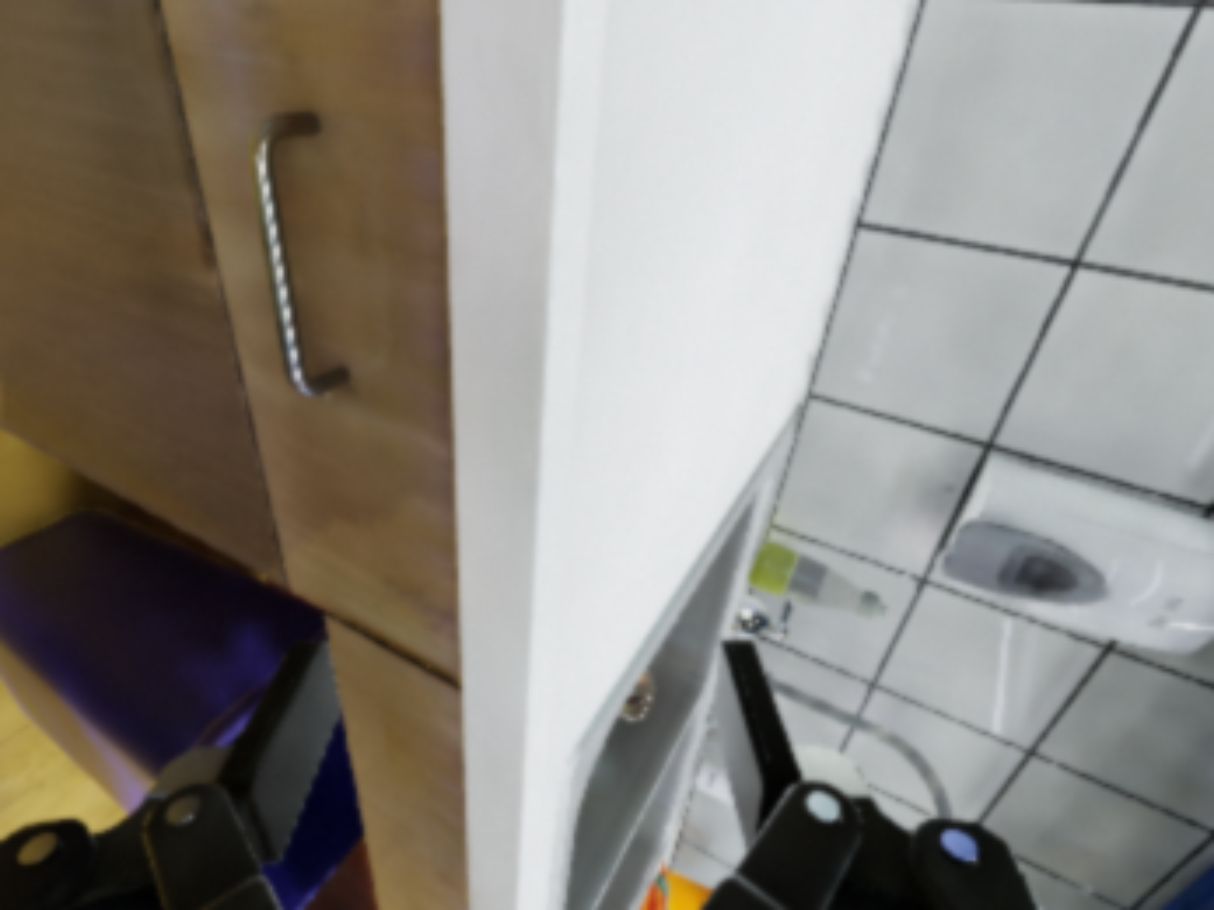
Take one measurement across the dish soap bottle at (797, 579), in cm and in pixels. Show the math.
Real size: about 13.2 cm
Edges: (756, 559), (857, 609)
Size in the image = sqrt((857 - 756)^2 + (609 - 559)^2) = 113 px
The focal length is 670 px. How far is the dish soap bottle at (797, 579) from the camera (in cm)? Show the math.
Distance from the camera = focal length * real size / size in the image = 670 * 13.2 / 113 = 78.3 cm
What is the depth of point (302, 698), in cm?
13.4
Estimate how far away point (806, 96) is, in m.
0.367
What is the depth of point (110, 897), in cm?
10.0
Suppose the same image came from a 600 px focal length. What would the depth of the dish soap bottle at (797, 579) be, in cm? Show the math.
Distance from the camera = focal length * real size / size in the image = 600 * 13.2 / 113 = 70.1 cm
